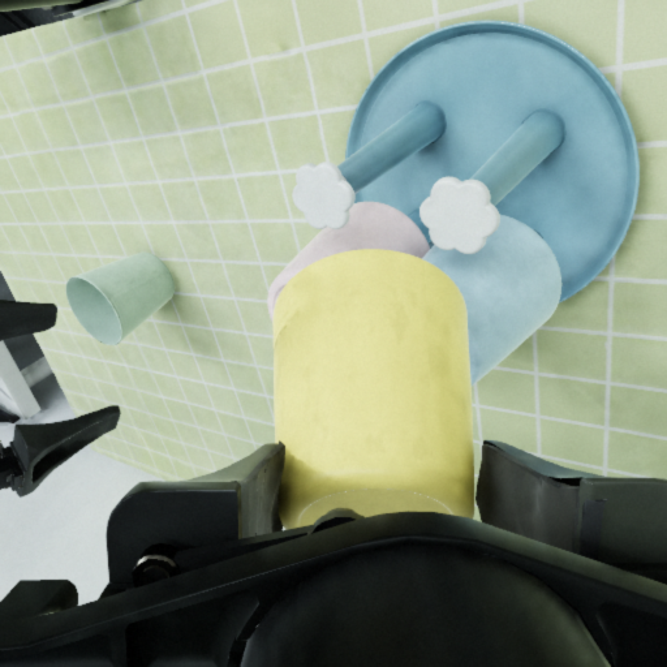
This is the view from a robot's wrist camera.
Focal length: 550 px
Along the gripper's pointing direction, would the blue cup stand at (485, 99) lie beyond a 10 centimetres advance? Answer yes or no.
Yes.
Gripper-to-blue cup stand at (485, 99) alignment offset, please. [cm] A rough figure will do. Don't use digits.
Right by eight centimetres / up by sixteen centimetres.
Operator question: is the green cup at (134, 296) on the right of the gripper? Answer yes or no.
No.
